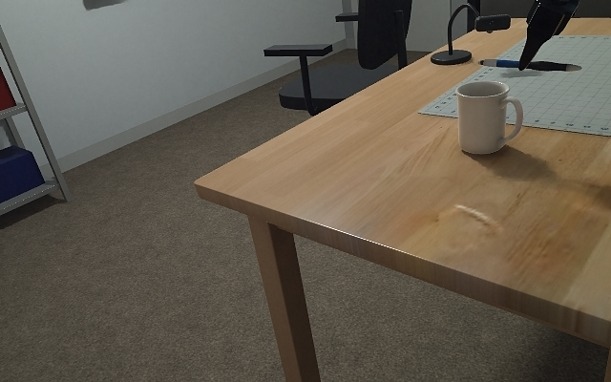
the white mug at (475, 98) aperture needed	0.093 meters
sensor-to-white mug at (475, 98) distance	0.739 meters
